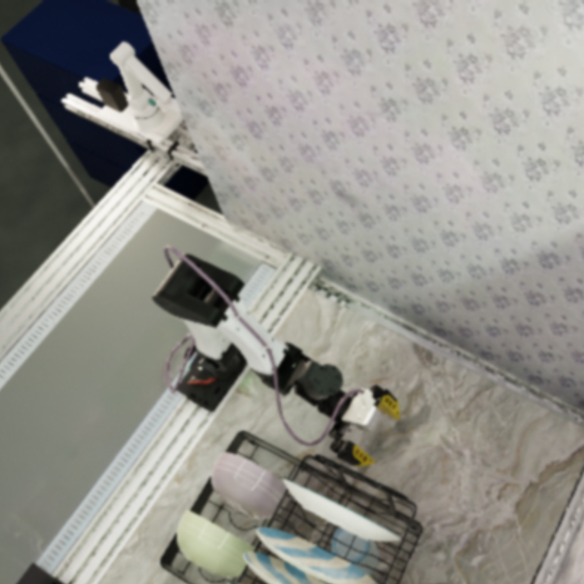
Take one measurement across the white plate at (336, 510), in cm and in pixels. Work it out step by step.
Actual size ≈ 16.7 cm
Edge pixels: (288, 490), (389, 540)
Size in the image = √((389 - 288)² + (540 - 490)²) = 113 px
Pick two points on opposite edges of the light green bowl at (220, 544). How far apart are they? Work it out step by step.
Actual size ≈ 7.6 cm
Edge pixels: (200, 565), (221, 528)
Size in the image = √((221 - 200)² + (565 - 528)²) = 43 px
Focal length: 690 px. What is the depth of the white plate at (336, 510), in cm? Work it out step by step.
Depth = focal length · actual size / size in the image = 690 · 16.7 / 113 = 102.0 cm
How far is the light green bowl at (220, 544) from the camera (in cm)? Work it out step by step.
Depth = focal length · actual size / size in the image = 690 · 7.6 / 43 = 122.0 cm
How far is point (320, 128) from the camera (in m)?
1.154
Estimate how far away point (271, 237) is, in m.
1.627
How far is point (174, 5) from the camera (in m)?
1.095
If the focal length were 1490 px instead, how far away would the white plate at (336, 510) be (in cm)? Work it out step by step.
Depth = focal length · actual size / size in the image = 1490 · 16.7 / 113 = 220.2 cm
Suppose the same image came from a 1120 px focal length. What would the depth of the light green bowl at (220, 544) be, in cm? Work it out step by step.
Depth = focal length · actual size / size in the image = 1120 · 7.6 / 43 = 198.0 cm
